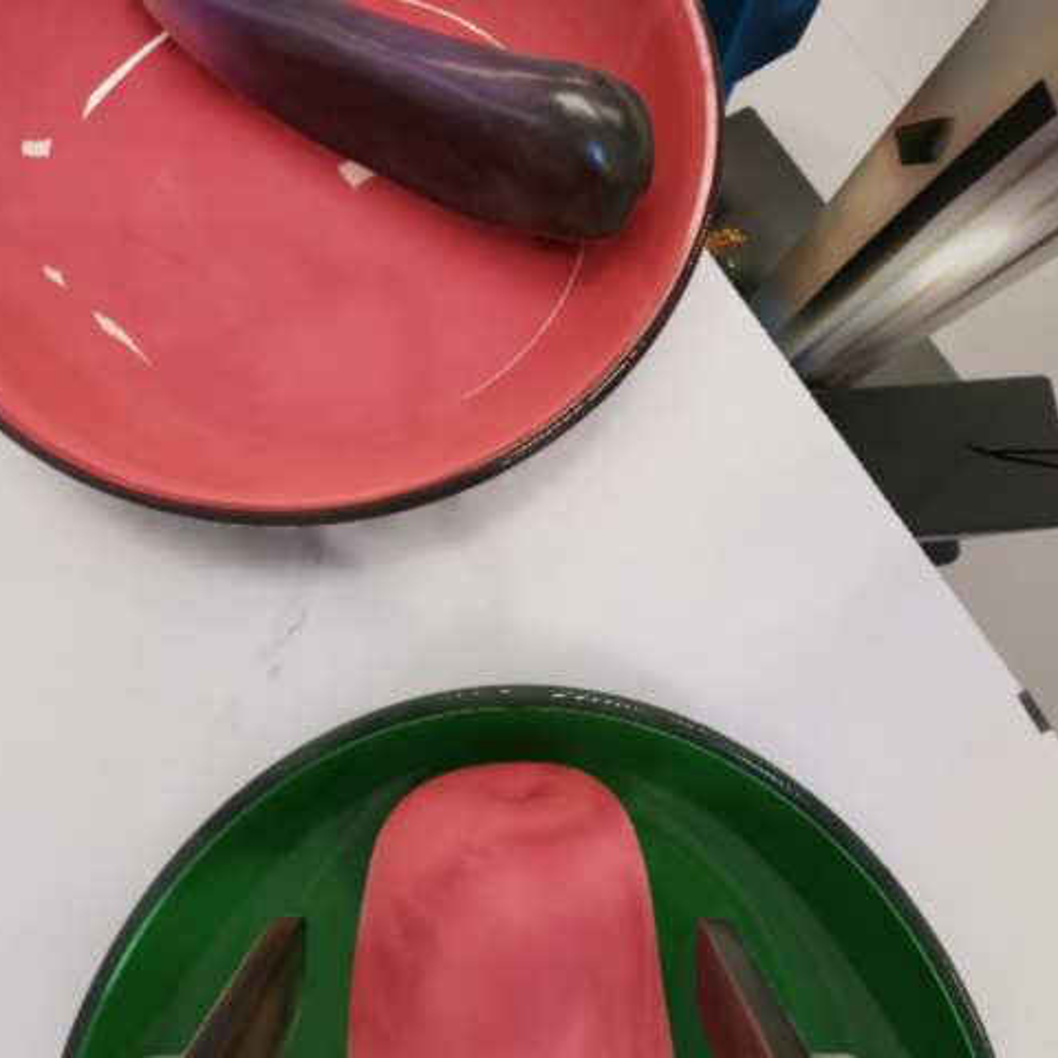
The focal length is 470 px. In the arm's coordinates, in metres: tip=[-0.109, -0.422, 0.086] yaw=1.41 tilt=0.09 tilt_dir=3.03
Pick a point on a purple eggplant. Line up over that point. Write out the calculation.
Purple eggplant: at (340, 91)
Spot straight below the gripper: (506, 867)
Offset right in the picture: about -0.049 m
Offset up in the picture: about 0.227 m
Picture right, in the arm's axes = (cos(yaw), sin(yaw)) = (cos(1.41), sin(1.41)) = (0.160, 0.987)
Picture up, in the arm's axes = (-sin(yaw), cos(yaw)) = (-0.987, 0.160)
Move = offset right * picture right + offset up * picture up = -0.049 * (0.160, 0.987) + 0.227 * (-0.987, 0.160) = (-0.232, -0.012) m
New position = tip + move = (-0.109, -0.422) + (-0.232, -0.012) = (-0.341, -0.434) m
Length of the move = sqrt((-0.232)^2 + (-0.012)^2) = 0.232 m
Lined up already (within 0.02 m)? 0.232 >= 0.02, so no
